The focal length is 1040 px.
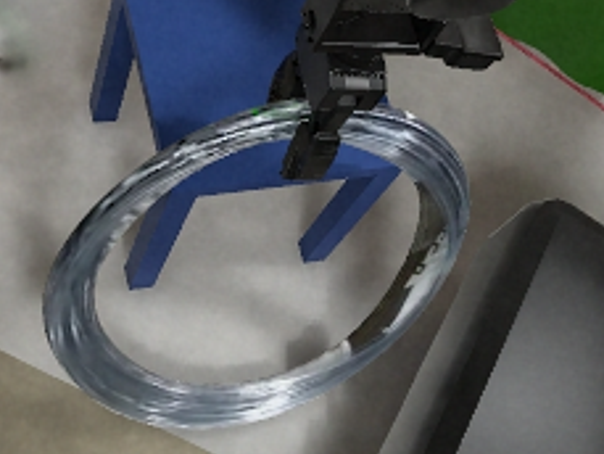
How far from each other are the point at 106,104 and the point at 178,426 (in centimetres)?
41.0

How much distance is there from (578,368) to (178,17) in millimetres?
573

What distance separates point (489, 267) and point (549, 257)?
0.242 feet

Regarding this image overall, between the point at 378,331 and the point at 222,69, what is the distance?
0.351 metres

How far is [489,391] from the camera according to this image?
42.53 inches

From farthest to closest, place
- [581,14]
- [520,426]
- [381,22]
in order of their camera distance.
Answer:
[520,426] → [581,14] → [381,22]

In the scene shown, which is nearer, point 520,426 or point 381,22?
point 381,22

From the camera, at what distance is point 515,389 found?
1090 mm

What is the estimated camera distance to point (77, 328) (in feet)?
3.401

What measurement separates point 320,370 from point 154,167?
0.395m

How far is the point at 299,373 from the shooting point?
1.225 meters

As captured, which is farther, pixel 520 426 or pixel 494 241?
pixel 494 241

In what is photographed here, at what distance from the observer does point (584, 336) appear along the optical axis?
114.0cm

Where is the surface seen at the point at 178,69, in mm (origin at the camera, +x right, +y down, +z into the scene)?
(-127, -161, 1073)

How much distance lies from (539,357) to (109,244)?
1.558 feet

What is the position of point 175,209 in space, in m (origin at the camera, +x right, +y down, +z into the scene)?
(-0.129, -0.017, 1.064)

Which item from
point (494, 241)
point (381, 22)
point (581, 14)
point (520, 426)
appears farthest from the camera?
point (494, 241)

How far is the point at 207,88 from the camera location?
1.075 m

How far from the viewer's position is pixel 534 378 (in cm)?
110.2

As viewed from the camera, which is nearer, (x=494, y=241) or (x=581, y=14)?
(x=581, y=14)

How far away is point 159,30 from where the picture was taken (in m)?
1.084

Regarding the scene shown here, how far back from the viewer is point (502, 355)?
3.614 ft

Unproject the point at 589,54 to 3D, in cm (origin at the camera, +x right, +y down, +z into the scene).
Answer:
(28.5, -17.2, 101.8)
